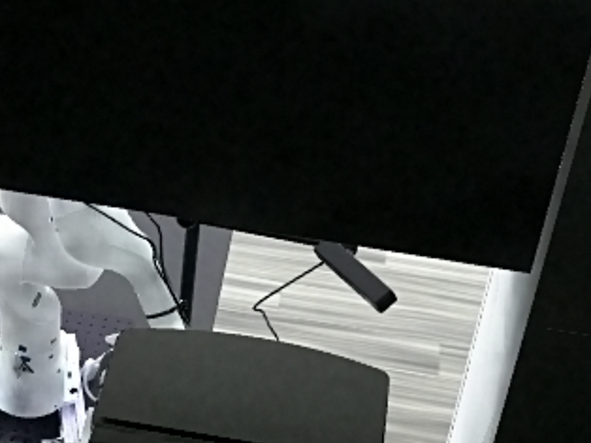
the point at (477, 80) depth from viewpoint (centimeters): 134
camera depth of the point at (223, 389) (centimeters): 176
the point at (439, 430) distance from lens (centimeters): 401
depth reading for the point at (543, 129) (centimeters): 136
